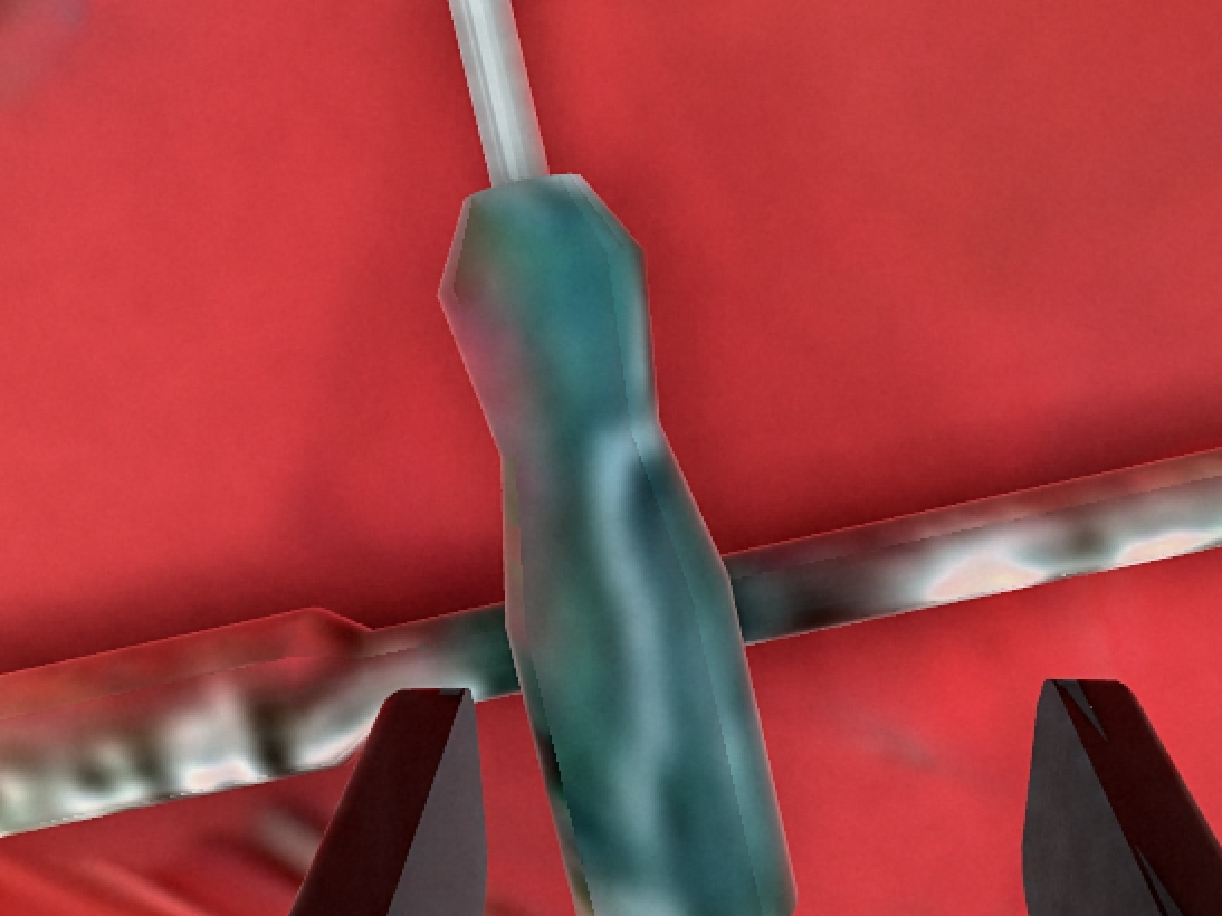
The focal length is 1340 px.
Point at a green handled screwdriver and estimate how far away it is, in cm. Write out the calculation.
Pixel: (559, 369)
Opposite edges: (502, 519), (685, 479)
Size in pixels = sqrt((685 - 502)**2 + (519 - 479)**2) = 187 px
Actual size ~ 2.2 cm
Depth = focal length * actual size / size in pixels = 1340 * 2.2 / 187 = 15.8 cm
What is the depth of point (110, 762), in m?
0.181
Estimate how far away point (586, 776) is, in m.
0.155
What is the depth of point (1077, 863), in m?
0.097
